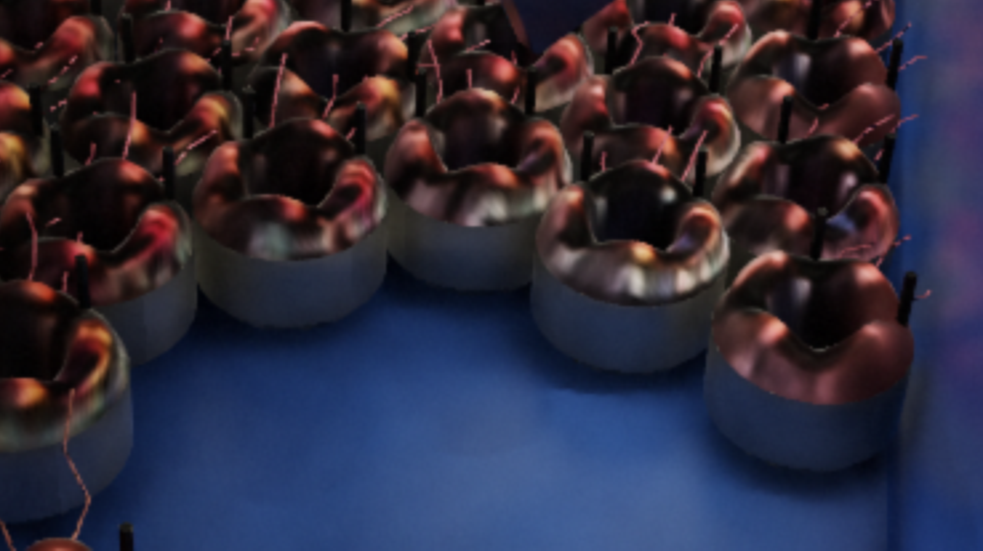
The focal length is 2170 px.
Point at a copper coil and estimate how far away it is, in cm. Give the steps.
Pixel: (294, 256)
Edges: (194, 191), (385, 191)
Span in pixels = 385 - 194 = 191 px
Real span: about 3.5 cm
Depth = focal length * real span / span in pixels = 2170 * 3.5 / 191 = 39.8 cm
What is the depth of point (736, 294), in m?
0.380
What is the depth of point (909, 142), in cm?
44.8
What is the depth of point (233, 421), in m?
0.379
